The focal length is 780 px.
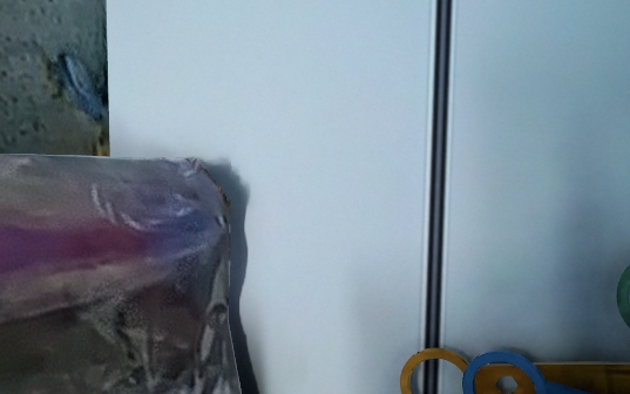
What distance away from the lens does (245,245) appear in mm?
362

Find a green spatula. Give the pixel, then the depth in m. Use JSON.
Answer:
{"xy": [625, 308], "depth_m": 0.276}

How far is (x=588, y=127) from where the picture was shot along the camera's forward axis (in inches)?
11.26

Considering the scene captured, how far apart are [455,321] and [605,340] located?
0.06 meters

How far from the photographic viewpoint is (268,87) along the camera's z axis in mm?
348

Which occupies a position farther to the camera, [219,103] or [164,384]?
[219,103]

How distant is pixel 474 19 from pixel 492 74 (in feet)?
0.07

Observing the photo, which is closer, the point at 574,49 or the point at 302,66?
the point at 574,49

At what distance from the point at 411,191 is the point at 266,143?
0.07 m

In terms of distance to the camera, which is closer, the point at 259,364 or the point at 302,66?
the point at 302,66

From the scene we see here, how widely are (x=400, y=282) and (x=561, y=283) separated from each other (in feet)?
0.22

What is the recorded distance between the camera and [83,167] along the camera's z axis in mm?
312

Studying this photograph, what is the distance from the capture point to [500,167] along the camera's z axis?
303 mm

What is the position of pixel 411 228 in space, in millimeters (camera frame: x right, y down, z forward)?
(40, 13, 322)

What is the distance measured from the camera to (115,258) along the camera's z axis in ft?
0.95

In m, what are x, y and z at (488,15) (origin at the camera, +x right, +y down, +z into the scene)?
(0.066, -0.069, 0.299)

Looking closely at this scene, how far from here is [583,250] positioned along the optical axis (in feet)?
0.95

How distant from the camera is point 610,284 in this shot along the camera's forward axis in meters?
0.29
